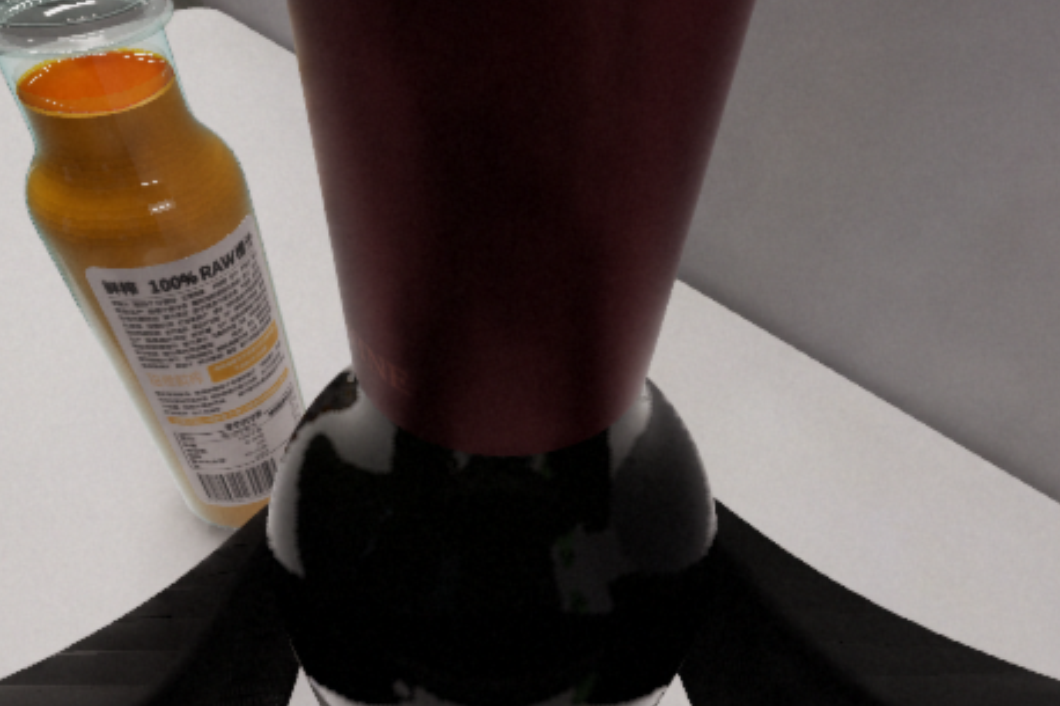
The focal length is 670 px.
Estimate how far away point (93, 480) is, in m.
0.272
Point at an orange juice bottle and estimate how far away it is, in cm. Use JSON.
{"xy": [200, 332], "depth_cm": 18.4}
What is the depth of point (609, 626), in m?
0.069
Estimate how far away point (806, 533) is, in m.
0.266
